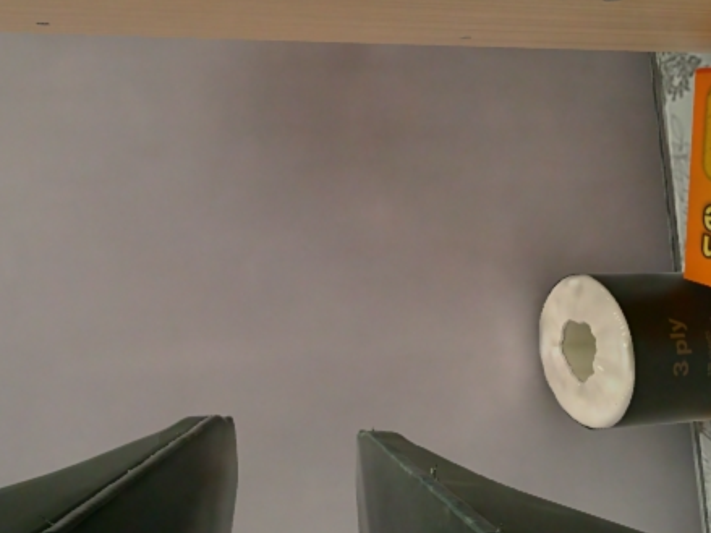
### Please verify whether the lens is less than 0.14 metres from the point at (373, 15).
Nope

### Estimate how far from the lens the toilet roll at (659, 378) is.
41.8 centimetres

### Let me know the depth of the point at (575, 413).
46.3 centimetres

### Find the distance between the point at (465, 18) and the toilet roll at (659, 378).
25.4 centimetres

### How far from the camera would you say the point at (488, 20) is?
30.0 centimetres

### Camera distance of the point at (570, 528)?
3.9 centimetres

